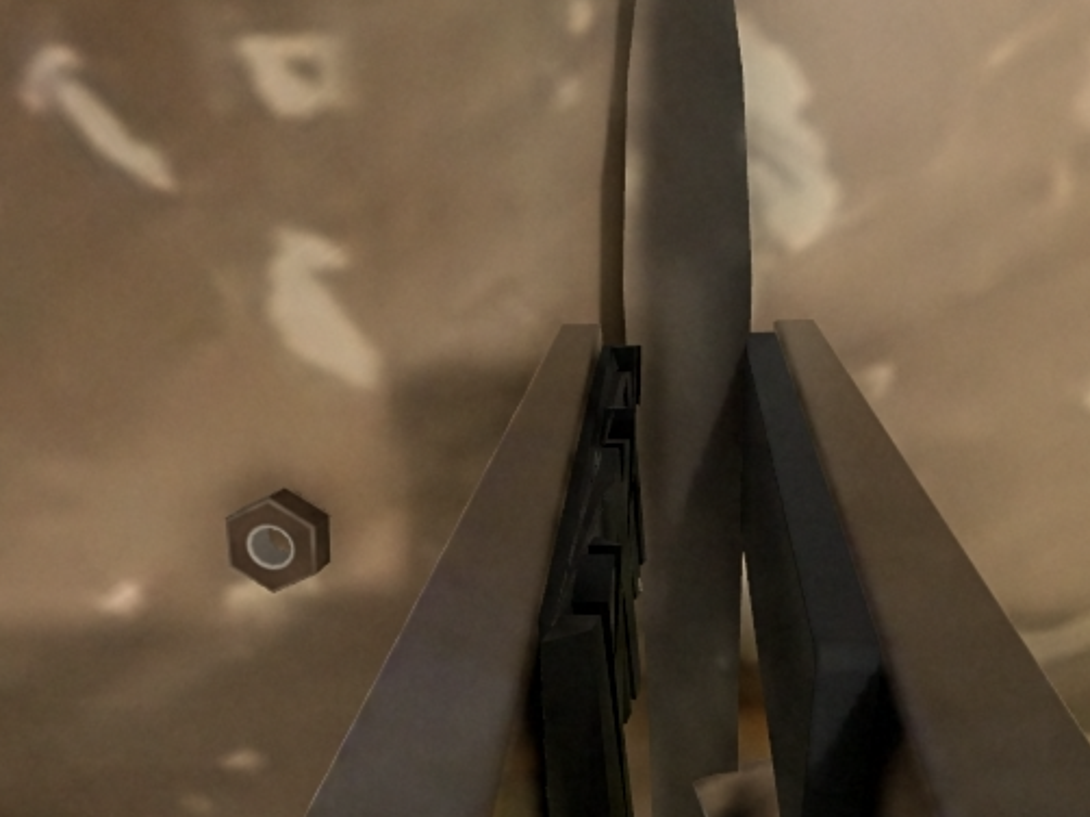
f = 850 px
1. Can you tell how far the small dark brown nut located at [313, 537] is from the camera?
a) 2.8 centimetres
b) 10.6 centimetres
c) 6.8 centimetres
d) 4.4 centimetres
b)
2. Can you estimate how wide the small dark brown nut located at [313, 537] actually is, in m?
0.014 metres
